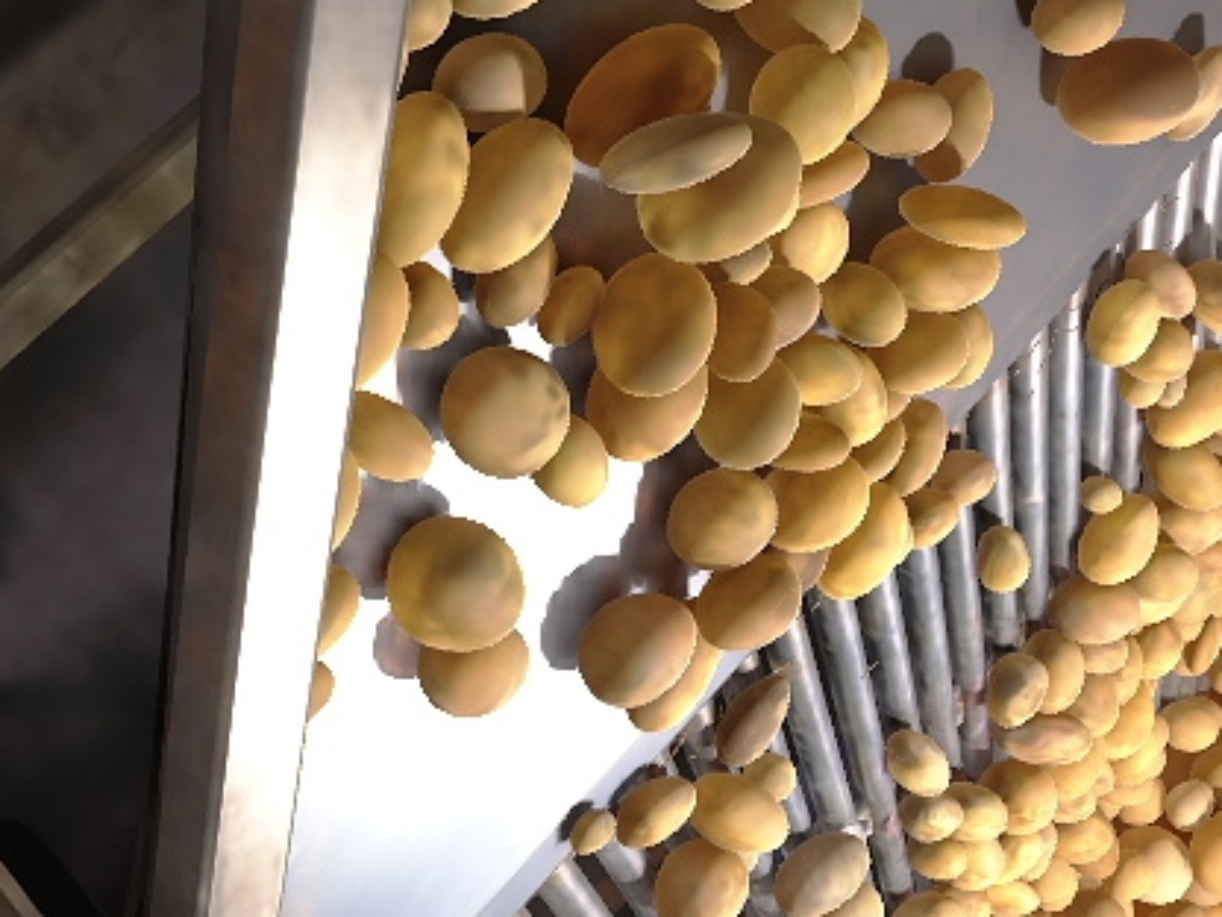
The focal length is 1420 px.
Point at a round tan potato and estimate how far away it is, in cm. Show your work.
Location: (688, 897)
Opposite edges: (655, 887), (748, 887)
Size in pixels = 748 - 655 = 93 px
True size ≈ 4.3 cm
Depth = focal length · true size / size in pixels = 1420 · 4.3 / 93 = 65.7 cm
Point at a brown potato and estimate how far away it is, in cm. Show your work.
Location: (832, 877)
Opposite edges: (784, 911), (857, 837)
Size in pixels = √((857 - 784)² + (911 - 837)²) = 104 px
True size ≈ 5.7 cm
Depth = focal length · true size / size in pixels = 1420 · 5.7 / 104 = 77.8 cm
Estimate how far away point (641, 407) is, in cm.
45.7
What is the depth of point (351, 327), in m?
0.328
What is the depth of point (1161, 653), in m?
0.977
